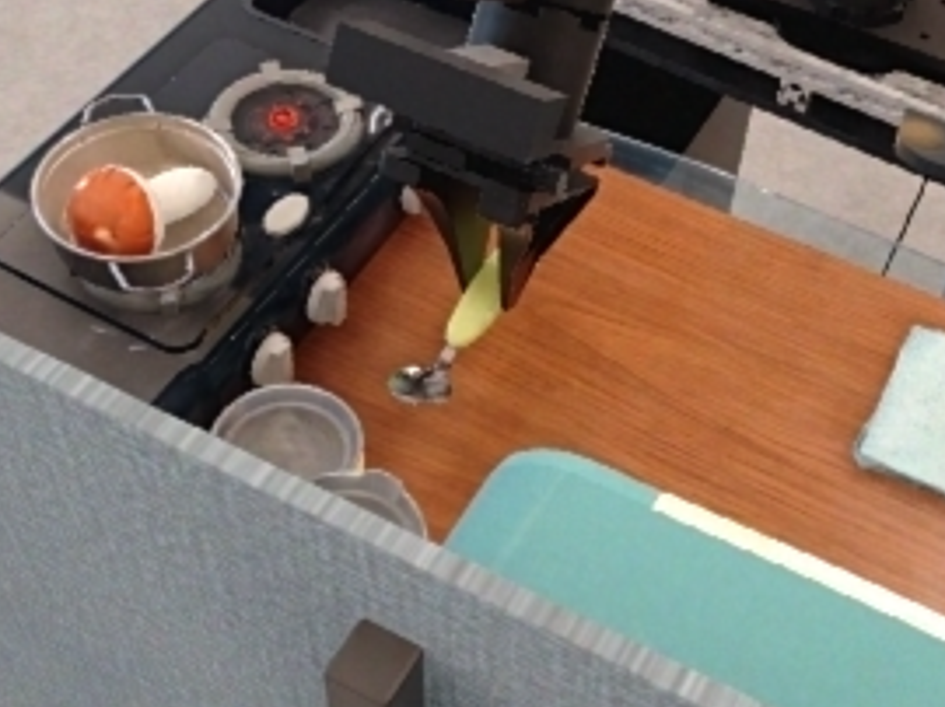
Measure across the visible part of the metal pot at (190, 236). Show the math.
Real size ≈ 9.9 cm
Edge pixels: (46, 154), (230, 246)
Size in pixels = √((230 − 46)² + (246 − 154)²) = 206 px
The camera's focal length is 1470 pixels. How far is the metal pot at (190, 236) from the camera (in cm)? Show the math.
Depth = focal length × real size / size in pixels = 1470 × 9.9 / 206 = 70.6 cm
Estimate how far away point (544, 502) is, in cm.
51.3
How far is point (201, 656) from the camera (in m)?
0.507
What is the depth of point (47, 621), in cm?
56.1
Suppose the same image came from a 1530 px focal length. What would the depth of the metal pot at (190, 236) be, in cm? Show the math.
Depth = focal length × real size / size in pixels = 1530 × 9.9 / 206 = 73.5 cm
